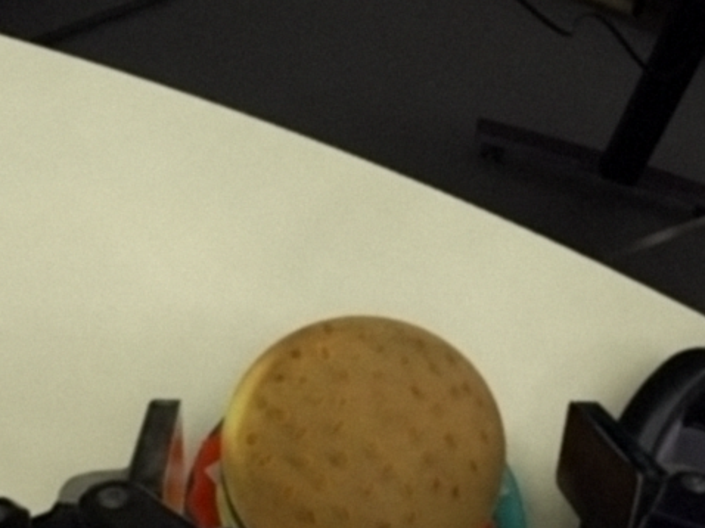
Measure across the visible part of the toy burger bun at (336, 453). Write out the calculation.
True size ≈ 6.4 cm
Opposite edges: (222, 469), (504, 431)
Size in pixels = √((504 - 222)² + (469 - 431)²) = 285 px
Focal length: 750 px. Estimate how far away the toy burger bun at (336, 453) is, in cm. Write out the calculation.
Depth = focal length × true size / size in pixels = 750 × 6.4 / 285 = 16.8 cm
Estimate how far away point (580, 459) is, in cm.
14.9
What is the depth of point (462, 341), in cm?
25.9
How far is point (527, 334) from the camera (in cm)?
26.2
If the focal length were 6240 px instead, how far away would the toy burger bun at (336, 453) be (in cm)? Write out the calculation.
Depth = focal length × true size / size in pixels = 6240 × 6.4 / 285 = 140.1 cm
